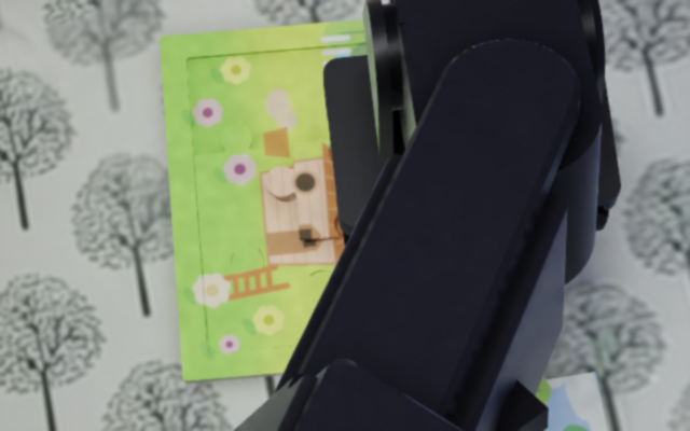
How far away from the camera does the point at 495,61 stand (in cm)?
72.0

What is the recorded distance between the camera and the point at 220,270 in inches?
37.35

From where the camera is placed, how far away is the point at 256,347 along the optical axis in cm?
93.9

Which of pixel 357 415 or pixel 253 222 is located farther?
pixel 253 222

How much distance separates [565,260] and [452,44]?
0.080 m

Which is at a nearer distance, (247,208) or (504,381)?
(504,381)

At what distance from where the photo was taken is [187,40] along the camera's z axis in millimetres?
979

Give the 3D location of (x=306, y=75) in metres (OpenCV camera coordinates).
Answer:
(-0.016, -0.058, 0.976)

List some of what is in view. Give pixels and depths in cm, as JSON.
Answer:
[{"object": "puzzle board", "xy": [196, 103], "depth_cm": 97.3}]

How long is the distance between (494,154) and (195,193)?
28.4 cm

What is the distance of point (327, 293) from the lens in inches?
26.60

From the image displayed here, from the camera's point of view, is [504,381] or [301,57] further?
[301,57]

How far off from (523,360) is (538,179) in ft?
0.173

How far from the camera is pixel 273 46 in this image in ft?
3.208

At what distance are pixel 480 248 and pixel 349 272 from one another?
0.038 metres

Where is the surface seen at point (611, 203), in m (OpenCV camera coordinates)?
(0.096, -0.004, 0.854)

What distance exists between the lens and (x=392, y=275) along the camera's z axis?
66.7 cm

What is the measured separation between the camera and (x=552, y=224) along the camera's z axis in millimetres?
689
